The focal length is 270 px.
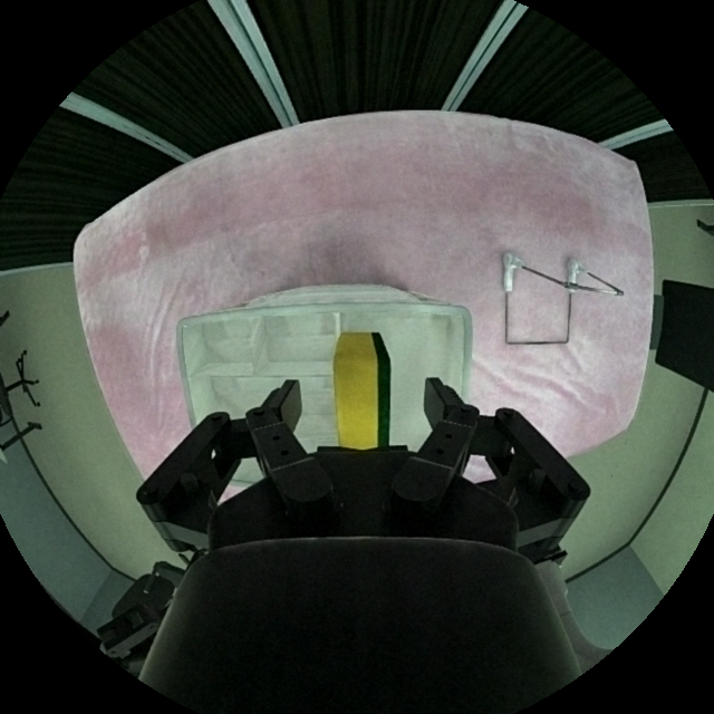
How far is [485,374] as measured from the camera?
418mm

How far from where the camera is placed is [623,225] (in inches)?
12.48

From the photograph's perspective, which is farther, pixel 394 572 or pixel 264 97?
pixel 264 97

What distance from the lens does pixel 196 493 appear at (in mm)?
67

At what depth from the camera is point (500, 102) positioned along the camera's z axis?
1.526ft

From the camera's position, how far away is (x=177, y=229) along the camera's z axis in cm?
35.2

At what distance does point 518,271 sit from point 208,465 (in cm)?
46.0

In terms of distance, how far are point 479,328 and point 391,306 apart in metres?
0.293

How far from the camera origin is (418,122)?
298 mm

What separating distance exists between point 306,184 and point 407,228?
0.165 m

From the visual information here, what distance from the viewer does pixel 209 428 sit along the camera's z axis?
0.093 metres

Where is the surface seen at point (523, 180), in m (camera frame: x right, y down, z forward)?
(0.277, -0.294, 0.317)

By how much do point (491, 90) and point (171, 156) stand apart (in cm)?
110.5

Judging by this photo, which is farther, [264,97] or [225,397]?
[264,97]

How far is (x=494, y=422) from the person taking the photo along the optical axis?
10.1cm

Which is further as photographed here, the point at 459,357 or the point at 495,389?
the point at 495,389

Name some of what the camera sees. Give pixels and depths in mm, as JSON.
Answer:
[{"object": "metal wire stand", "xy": [573, 267], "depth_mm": 337}, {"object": "yellow sponge", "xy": [368, 392], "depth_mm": 135}]

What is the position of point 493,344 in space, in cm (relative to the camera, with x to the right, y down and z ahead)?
(22.5, -2.1, 40.3)
